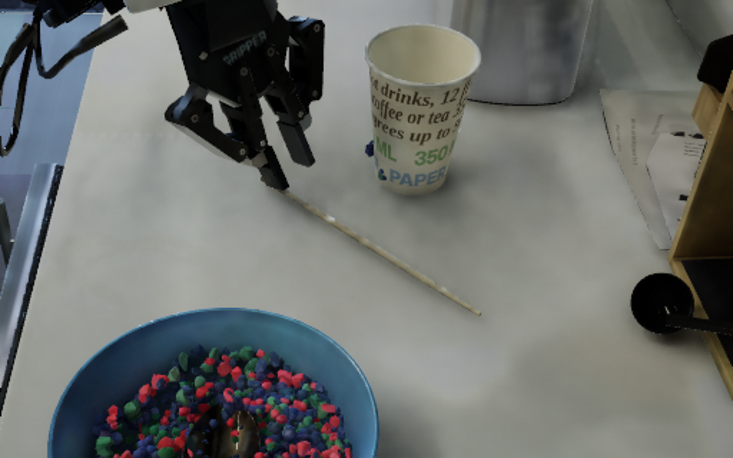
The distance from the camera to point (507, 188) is 32.3 inches.
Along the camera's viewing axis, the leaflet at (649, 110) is 36.0 inches out.
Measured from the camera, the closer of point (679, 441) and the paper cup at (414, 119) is point (679, 441).
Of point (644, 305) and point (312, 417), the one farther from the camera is point (644, 305).
